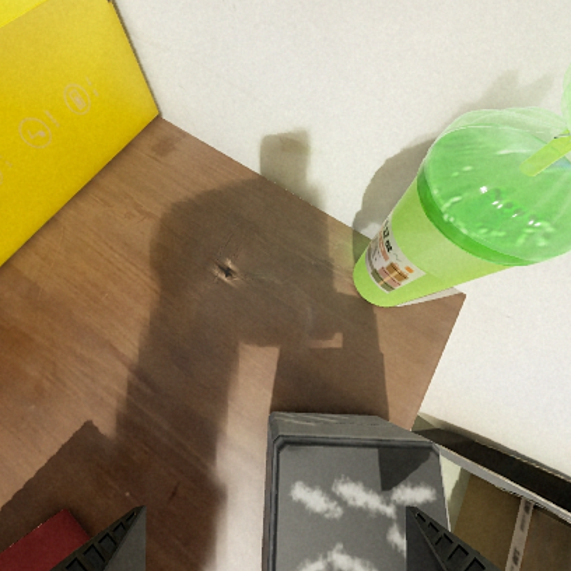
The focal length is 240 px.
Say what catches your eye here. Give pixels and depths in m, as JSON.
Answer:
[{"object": "green tumbler", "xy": [493, 221], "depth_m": 0.106}]

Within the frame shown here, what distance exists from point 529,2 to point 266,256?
21.8 cm

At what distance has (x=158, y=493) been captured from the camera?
18.4 centimetres

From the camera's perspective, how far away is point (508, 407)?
0.445 meters

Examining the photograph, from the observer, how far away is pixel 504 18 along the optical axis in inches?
4.54

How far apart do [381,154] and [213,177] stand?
0.627 ft

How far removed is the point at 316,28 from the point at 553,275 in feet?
0.842

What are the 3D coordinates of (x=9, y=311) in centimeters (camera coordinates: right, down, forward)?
(-26.9, 2.5, 21.5)

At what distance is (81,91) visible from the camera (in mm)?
222

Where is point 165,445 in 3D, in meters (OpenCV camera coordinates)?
(-0.103, 0.134, 0.194)

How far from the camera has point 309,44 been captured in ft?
0.536

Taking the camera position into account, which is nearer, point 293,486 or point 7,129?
point 293,486

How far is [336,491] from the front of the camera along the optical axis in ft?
0.420

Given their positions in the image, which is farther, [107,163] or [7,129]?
[107,163]

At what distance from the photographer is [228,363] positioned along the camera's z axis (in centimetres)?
21.9

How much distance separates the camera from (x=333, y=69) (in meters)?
0.168

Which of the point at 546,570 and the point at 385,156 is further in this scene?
the point at 546,570

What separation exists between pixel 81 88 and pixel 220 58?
0.143 meters
